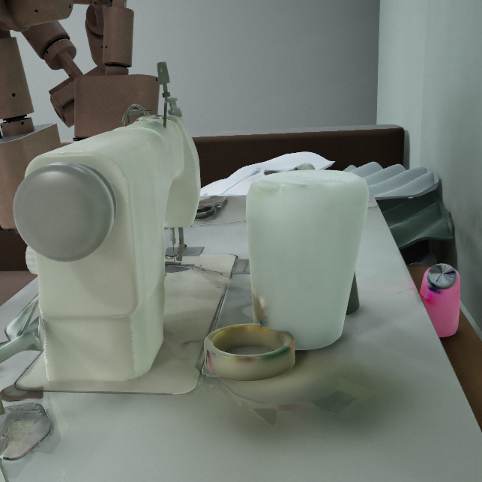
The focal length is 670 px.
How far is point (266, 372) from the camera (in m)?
0.636
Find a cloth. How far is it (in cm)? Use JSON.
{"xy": [416, 180], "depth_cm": 176.0}
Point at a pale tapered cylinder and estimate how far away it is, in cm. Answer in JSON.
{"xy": [295, 220], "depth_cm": 62.6}
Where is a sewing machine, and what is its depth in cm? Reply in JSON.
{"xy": [79, 258], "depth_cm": 54.8}
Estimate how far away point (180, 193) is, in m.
0.955
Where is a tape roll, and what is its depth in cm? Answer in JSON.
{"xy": [285, 351], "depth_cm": 64.3}
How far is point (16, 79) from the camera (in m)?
0.748
